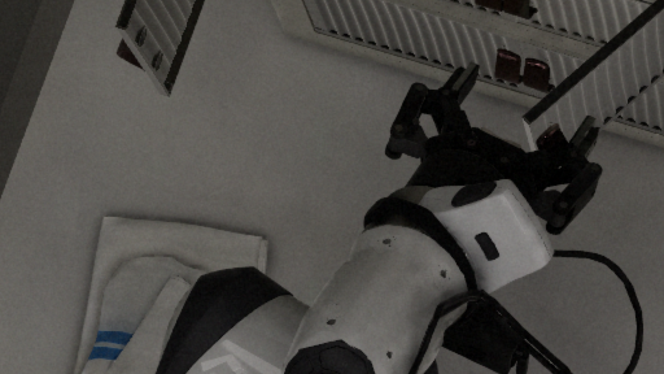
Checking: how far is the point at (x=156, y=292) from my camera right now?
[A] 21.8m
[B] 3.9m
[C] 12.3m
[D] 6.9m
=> B
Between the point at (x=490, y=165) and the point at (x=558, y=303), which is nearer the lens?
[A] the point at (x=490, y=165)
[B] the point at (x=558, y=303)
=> A
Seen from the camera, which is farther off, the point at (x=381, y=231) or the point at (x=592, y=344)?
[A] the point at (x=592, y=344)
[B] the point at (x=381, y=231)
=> A
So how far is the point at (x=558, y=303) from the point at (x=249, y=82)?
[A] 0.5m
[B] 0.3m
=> B
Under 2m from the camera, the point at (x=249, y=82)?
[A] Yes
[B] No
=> B
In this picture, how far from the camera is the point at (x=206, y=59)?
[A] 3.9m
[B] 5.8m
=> A
